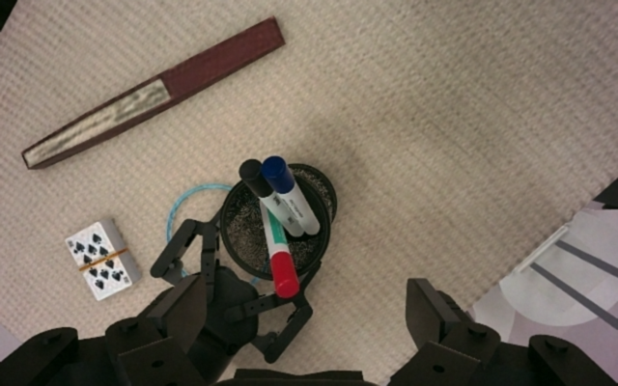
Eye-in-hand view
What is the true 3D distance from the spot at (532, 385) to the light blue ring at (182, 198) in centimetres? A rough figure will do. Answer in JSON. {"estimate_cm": 36}
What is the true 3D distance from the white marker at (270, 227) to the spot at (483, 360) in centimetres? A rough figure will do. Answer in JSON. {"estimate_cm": 23}
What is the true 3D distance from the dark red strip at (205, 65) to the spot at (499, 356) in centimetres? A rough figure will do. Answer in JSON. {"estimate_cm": 35}
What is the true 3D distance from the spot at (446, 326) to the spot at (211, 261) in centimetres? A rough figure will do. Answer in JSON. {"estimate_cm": 23}
